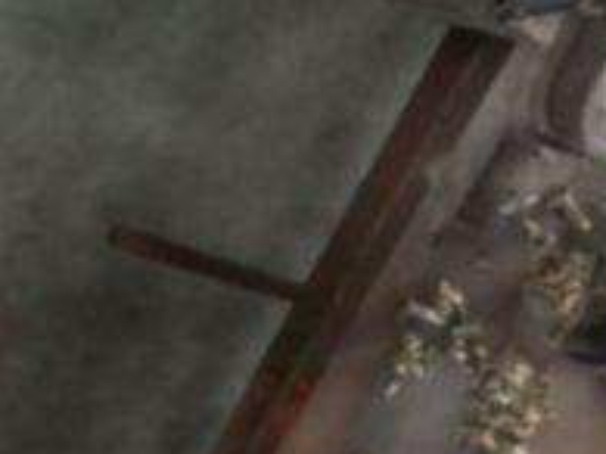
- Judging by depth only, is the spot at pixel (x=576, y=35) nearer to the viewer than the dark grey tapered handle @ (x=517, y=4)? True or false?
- false
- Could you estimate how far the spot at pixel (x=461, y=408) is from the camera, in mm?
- 907 mm or so.
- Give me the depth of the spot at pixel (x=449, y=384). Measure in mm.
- Close to 873 mm.
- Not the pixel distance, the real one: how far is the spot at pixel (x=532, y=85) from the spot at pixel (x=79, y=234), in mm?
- Looks like 1024 mm.
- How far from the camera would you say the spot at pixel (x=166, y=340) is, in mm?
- It's 1712 mm away.
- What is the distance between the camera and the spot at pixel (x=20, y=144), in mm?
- Its depth is about 1221 mm.
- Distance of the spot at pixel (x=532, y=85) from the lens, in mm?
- Its depth is about 724 mm.
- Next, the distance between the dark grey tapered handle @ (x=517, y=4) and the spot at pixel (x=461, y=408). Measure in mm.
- Roughly 504 mm.
